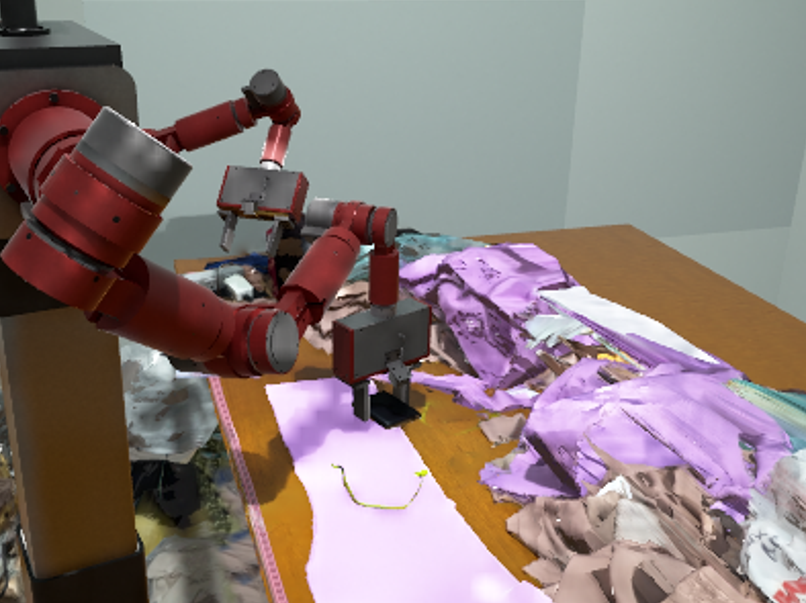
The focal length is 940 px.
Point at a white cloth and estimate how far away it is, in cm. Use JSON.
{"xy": [598, 305], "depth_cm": 151.4}
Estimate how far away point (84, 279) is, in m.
0.848
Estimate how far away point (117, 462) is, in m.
1.348
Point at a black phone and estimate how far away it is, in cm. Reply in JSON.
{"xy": [401, 411], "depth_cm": 138.1}
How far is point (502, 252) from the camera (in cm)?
157.1
